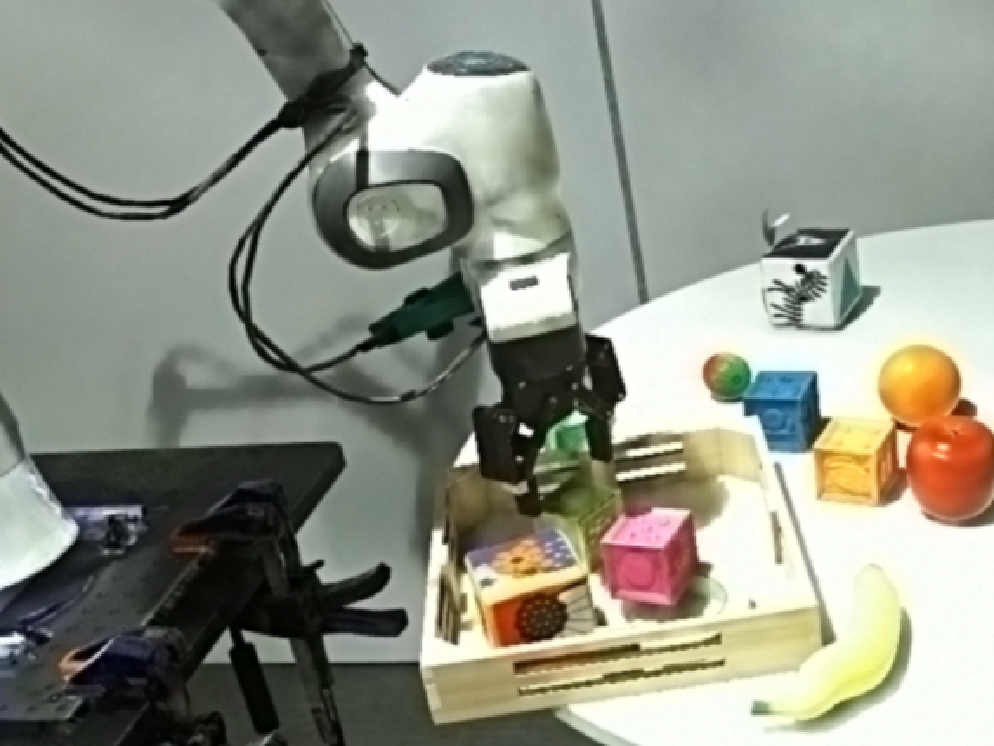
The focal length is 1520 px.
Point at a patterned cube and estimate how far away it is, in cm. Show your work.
Location: (821, 290)
Edges: (759, 266), (858, 270)
Size in pixels = sqrt((858 - 759)**2 + (270 - 266)**2) = 99 px
True size ~ 10.5 cm
Depth = focal length * true size / size in pixels = 1520 * 10.5 / 99 = 161.2 cm
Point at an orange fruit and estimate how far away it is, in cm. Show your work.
Location: (902, 382)
Edges: (890, 414), (948, 355)
Size in pixels = sqrt((948 - 890)**2 + (414 - 355)**2) = 83 px
True size ~ 7.0 cm
Depth = focal length * true size / size in pixels = 1520 * 7.0 / 83 = 128.2 cm
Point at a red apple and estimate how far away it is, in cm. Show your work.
Location: (968, 450)
Edges: (954, 415), (954, 520)
Size in pixels = 520 - 415 = 105 px
True size ~ 8.2 cm
Depth = focal length * true size / size in pixels = 1520 * 8.2 / 105 = 118.7 cm
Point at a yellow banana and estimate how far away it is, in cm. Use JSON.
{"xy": [876, 637], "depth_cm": 102.4}
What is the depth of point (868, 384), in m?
1.424
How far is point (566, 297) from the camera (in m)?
1.047
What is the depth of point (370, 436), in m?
2.244
